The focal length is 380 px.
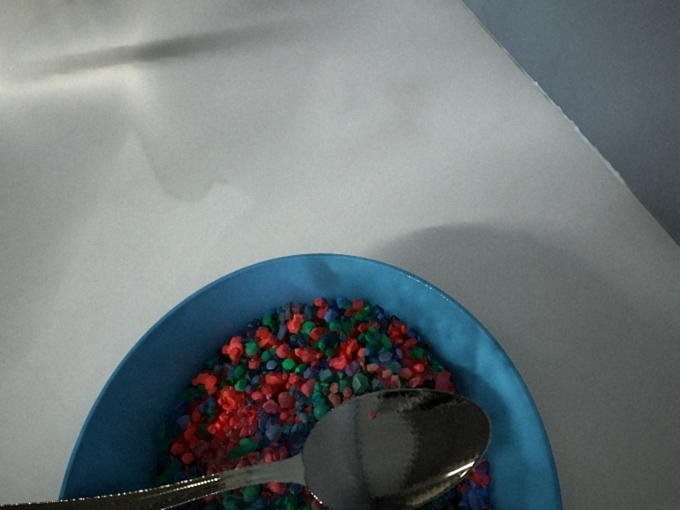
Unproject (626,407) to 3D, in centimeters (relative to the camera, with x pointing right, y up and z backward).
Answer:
(15.1, -8.1, -19.9)

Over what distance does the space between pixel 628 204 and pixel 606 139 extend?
6.1 cm

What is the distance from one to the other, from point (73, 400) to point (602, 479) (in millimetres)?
285

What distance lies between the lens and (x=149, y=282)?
0.266m

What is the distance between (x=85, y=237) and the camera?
295 mm

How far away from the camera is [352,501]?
13.9 centimetres

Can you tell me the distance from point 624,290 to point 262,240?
0.804ft

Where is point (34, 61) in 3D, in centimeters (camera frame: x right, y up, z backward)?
(-39.0, 24.8, -48.3)

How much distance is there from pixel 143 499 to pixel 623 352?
0.248m

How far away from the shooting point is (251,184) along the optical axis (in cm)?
32.0

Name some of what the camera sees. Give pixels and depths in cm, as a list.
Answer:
- silver spoon [429, 438]: 15.1 cm

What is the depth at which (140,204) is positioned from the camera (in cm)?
31.4

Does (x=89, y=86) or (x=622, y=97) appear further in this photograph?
(x=89, y=86)

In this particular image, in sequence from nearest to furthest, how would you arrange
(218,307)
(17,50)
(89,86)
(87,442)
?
(87,442) → (218,307) → (89,86) → (17,50)

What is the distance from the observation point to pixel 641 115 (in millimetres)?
272

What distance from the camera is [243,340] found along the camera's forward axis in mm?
191

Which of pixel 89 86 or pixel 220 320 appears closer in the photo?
pixel 220 320

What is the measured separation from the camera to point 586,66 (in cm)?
31.4
